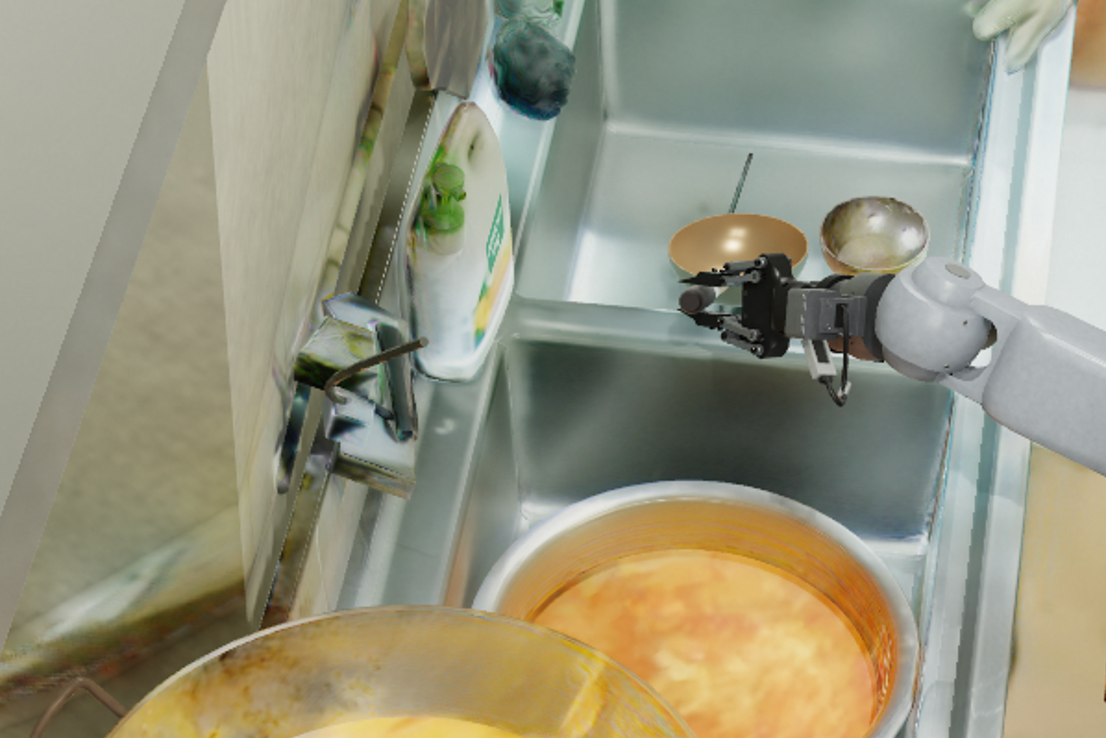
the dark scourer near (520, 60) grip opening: 0.08 meters
